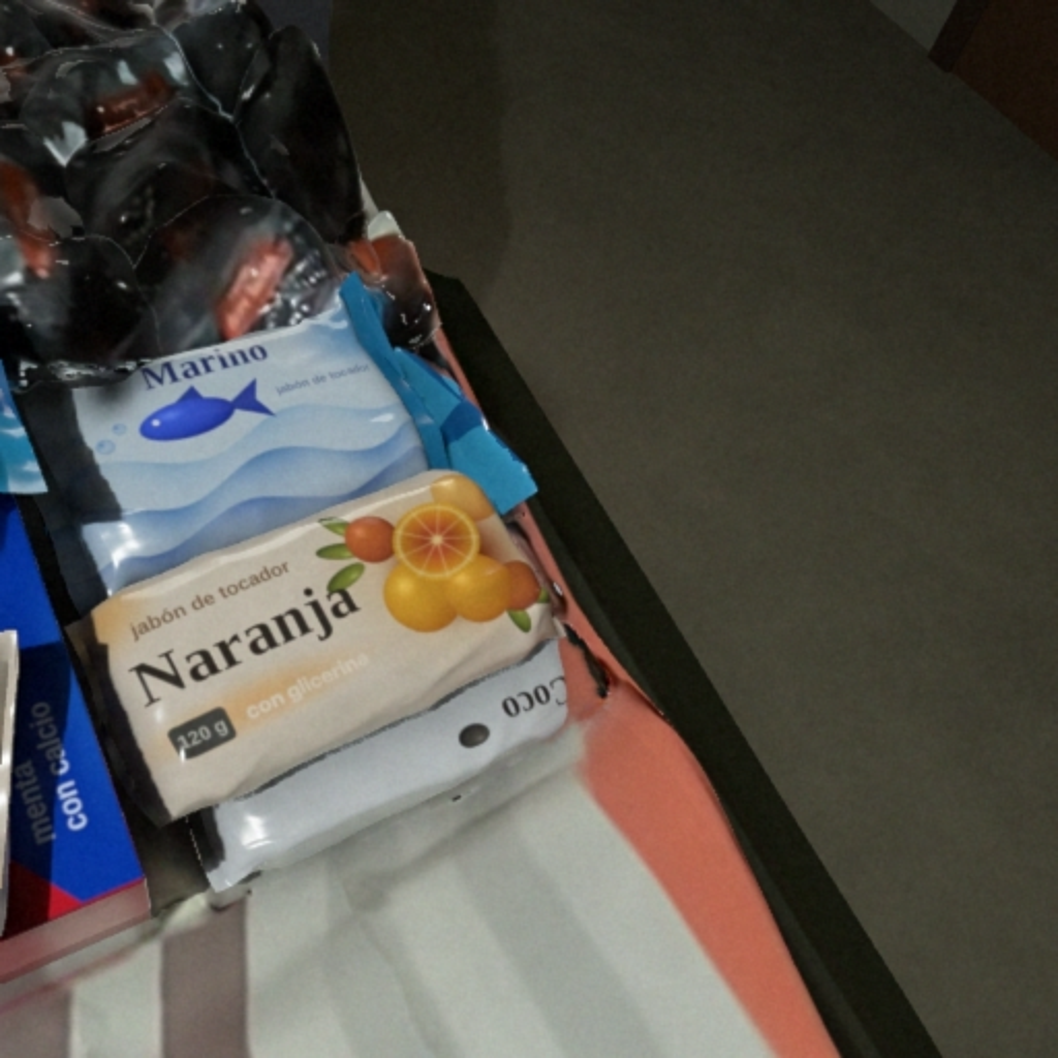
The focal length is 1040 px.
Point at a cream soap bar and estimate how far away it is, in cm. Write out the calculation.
Pixel: (199, 656)
Endpoints: (101, 727), (516, 547)
Size in the image = √((516 - 101)² + (727 - 547)²) = 452 px
Real size ≈ 10.7 cm
Distance = focal length × real size / size in the image = 1040 × 10.7 / 452 = 24.6 cm
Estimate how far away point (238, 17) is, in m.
0.352
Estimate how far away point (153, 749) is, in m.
0.227
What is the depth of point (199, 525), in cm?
26.5
